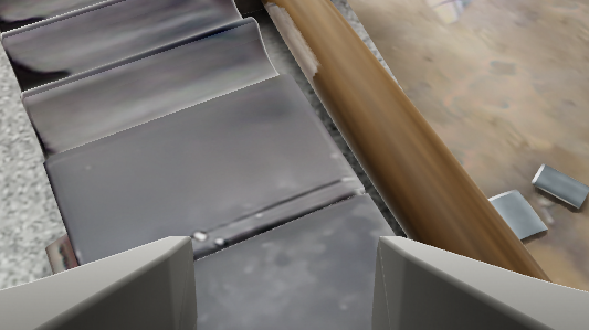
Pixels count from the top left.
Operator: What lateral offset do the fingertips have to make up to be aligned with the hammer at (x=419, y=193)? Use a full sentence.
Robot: The left-right offset of the hammer at (x=419, y=193) with respect to the end effector is 2in to the right.
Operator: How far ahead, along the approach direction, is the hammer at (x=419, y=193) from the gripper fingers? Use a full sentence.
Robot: Looking down the gripper's axis, the fingertips are behind the hammer at (x=419, y=193) by 6in.
